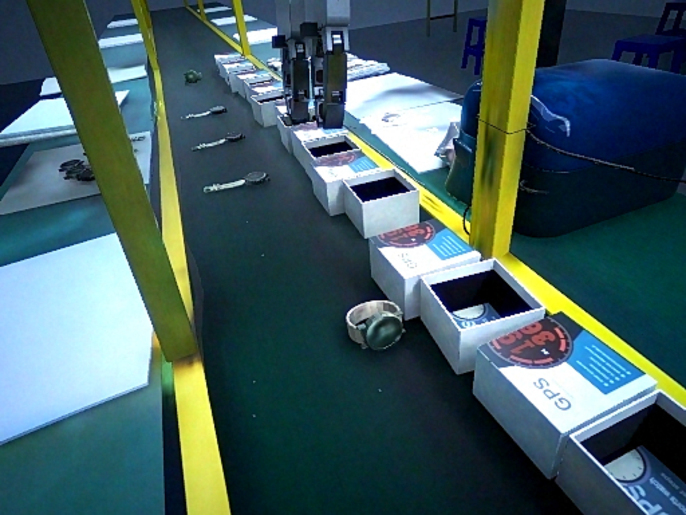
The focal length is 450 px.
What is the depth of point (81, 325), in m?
0.575
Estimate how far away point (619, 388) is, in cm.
36.1
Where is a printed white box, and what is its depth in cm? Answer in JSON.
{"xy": [327, 191], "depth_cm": 74.3}
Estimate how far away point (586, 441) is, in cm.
34.5
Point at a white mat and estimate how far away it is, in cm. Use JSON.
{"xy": [446, 110], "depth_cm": 115.5}
